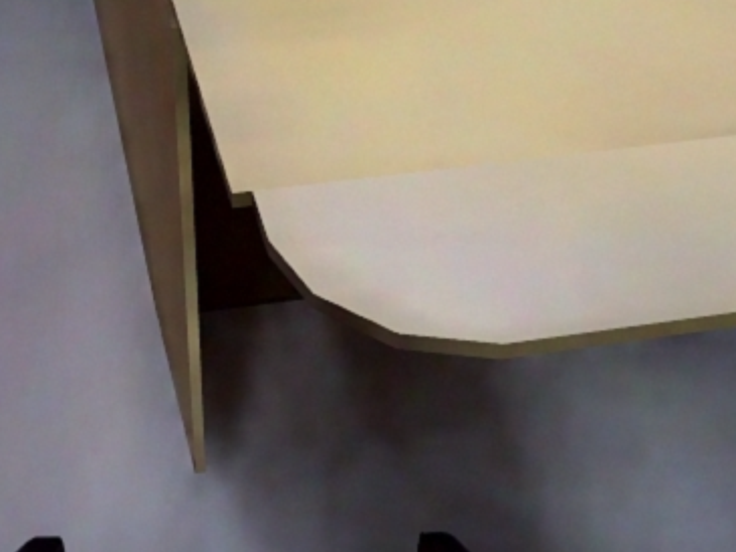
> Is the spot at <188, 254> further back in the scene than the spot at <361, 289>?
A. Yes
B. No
A
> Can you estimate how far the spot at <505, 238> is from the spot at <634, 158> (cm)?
1.7 centimeters
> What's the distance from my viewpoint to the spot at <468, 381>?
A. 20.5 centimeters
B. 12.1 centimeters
A
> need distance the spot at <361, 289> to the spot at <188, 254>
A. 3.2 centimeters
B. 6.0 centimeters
B
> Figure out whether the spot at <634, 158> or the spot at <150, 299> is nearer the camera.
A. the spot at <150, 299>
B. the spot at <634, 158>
B
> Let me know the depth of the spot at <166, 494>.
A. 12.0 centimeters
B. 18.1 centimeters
B
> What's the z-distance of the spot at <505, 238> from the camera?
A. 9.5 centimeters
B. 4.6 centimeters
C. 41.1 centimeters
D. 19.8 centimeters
A
